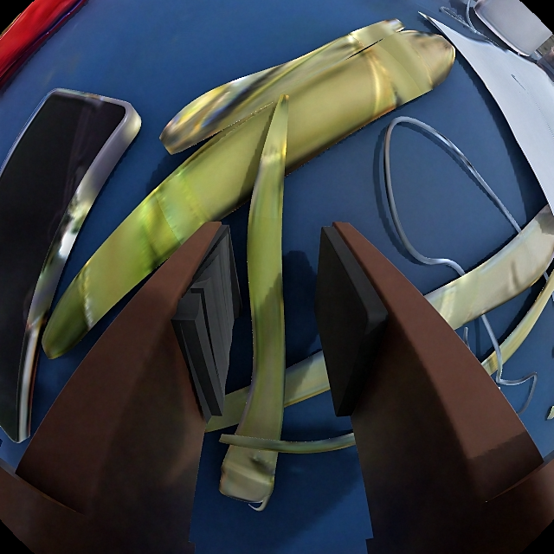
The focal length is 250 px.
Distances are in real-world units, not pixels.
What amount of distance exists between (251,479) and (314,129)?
4.54 inches

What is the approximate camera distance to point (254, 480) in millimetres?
64

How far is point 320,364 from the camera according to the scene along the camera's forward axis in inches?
2.78

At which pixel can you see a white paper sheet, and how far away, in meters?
(526,142), 0.077 meters

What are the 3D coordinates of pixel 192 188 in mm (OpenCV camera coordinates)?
(-24, -25, 65)

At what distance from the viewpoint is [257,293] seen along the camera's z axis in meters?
0.064

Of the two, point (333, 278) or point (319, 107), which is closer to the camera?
point (333, 278)

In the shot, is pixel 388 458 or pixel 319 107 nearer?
pixel 388 458

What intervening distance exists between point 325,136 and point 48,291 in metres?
0.113

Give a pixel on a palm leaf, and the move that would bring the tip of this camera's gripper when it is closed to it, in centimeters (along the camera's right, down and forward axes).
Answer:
[273,370], offset (-0.1, 2.7, -0.2)

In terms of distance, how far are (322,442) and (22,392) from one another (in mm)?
124

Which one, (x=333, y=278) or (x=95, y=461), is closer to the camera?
(x=95, y=461)

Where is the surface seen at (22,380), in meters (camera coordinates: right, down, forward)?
(-0.106, 0.043, 0.060)

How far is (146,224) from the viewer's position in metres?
0.063

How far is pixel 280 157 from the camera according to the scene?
0.063 metres

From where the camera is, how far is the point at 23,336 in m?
0.061

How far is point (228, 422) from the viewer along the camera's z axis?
6.8 centimetres

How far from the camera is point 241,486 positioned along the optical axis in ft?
0.212

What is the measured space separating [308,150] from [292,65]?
3.9 cm
